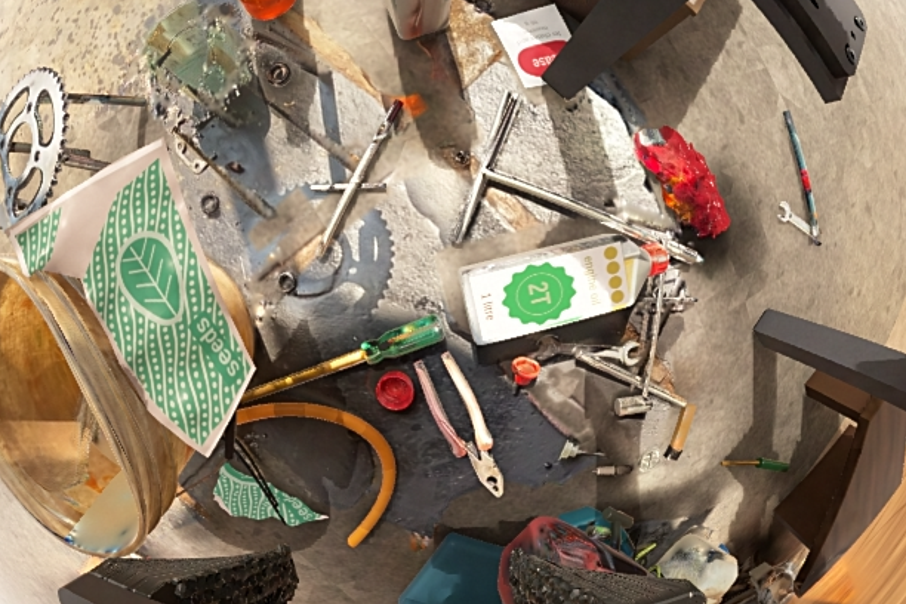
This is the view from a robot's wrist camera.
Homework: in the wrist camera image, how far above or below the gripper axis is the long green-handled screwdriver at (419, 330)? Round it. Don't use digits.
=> up: nine centimetres
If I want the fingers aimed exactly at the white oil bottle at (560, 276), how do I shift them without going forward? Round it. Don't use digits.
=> right: fourteen centimetres / up: fourteen centimetres
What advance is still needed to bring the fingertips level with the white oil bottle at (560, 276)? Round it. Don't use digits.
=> twenty-six centimetres
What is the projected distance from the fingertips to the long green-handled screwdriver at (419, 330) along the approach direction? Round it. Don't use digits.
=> thirty centimetres
